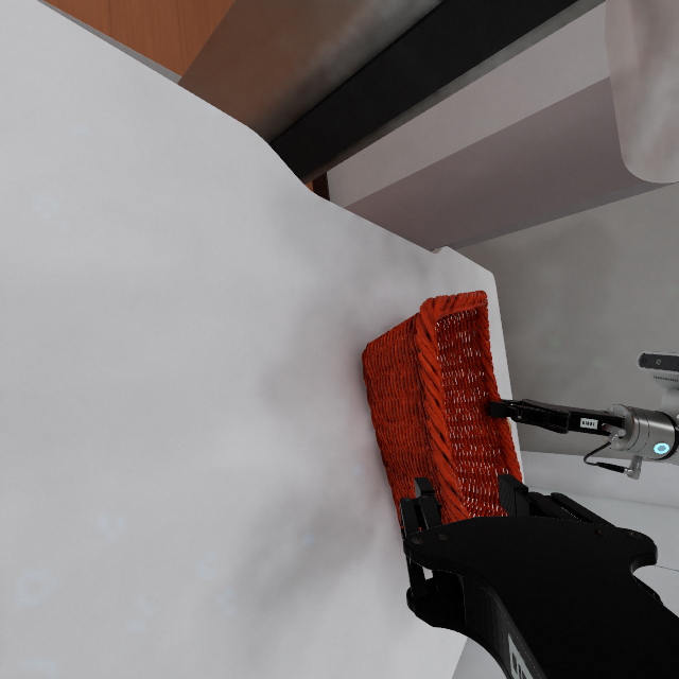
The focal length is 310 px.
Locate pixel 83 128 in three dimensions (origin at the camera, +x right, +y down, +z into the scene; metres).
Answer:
(-0.125, -0.103, 0.152)

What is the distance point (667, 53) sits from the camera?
162mm

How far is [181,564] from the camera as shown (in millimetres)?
162

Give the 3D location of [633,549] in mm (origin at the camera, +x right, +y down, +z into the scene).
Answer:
(103, 73, 109)

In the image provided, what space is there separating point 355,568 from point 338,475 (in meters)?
0.081

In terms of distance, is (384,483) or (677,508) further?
(677,508)

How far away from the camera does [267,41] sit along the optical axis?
345mm

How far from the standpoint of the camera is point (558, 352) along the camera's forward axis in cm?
85.2

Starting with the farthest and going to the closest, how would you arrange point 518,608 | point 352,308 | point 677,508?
1. point 677,508
2. point 352,308
3. point 518,608

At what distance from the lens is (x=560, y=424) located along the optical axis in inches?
14.40

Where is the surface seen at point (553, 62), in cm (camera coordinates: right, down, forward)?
(61.5, -79.9, 89.5)

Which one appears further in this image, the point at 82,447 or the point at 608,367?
the point at 608,367

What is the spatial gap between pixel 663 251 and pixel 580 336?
24.8 cm

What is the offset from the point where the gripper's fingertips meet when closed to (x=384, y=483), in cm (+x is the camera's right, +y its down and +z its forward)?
(-2.9, 5.5, 13.0)

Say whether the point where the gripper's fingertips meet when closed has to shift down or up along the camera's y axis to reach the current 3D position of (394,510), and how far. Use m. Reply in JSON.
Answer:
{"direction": "down", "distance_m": 0.087}

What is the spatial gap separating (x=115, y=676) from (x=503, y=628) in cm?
16.5

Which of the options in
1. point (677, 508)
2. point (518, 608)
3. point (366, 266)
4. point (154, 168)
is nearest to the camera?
point (518, 608)

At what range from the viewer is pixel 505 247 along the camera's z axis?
3.037ft

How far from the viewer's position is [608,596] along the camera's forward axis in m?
0.089

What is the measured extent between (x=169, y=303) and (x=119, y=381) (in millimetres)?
48

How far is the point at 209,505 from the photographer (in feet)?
0.579

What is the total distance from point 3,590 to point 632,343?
1062 millimetres

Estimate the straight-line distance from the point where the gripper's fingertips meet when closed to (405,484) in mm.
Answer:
117

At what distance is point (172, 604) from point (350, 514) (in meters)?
0.148

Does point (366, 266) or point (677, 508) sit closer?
point (366, 266)

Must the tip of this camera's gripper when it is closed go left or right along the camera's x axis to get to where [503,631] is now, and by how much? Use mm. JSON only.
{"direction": "left", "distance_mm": 27}

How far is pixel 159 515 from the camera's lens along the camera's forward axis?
0.514ft
